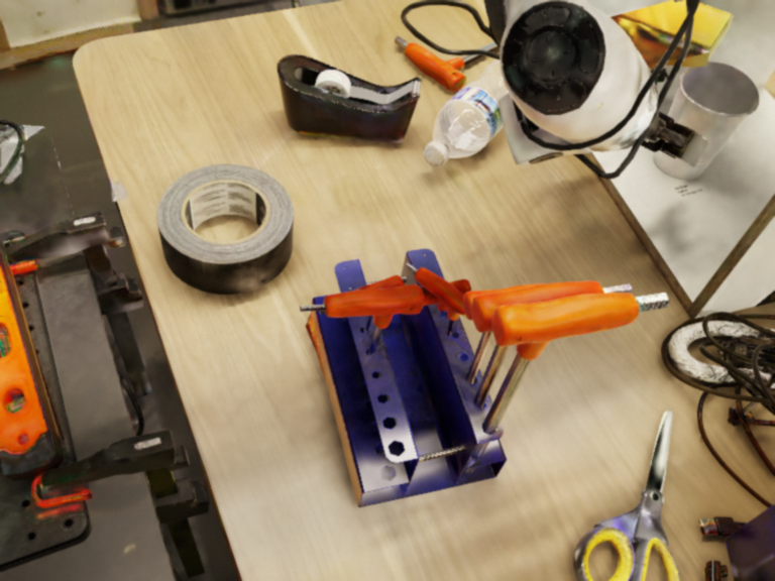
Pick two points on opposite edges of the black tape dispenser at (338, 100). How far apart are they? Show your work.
Physical size ≈ 14.7 cm
Edges: (280, 90), (412, 114)
Size in the image = √((412 − 280)² + (114 − 90)²) = 134 px
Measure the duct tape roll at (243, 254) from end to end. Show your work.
Physical size ≈ 12.4 cm
Edges: (158, 229), (293, 229)
Size in the image = 293 − 158 = 135 px
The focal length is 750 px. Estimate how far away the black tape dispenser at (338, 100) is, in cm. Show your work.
Depth = focal length × physical size / size in the image = 750 × 14.7 / 134 = 82.3 cm
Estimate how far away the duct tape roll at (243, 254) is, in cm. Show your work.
Depth = focal length × physical size / size in the image = 750 × 12.4 / 135 = 68.9 cm
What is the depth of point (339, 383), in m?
0.638
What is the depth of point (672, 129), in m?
0.688
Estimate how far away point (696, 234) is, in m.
0.812
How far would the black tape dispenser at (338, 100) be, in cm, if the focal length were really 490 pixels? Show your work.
Depth = focal length × physical size / size in the image = 490 × 14.7 / 134 = 53.8 cm
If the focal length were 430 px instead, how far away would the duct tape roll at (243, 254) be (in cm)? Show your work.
Depth = focal length × physical size / size in the image = 430 × 12.4 / 135 = 39.5 cm
